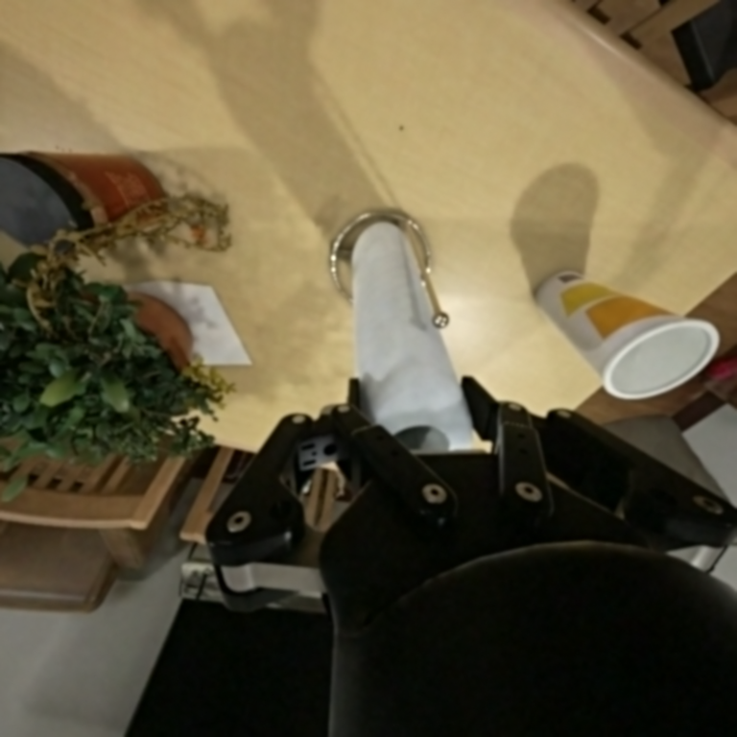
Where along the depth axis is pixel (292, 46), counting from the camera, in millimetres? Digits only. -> 258
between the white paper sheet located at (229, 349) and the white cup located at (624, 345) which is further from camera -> white paper sheet
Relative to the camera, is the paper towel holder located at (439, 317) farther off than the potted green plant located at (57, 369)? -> no
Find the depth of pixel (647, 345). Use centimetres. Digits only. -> 31
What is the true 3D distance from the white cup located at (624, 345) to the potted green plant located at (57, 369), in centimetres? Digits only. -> 46
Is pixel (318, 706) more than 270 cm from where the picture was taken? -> no
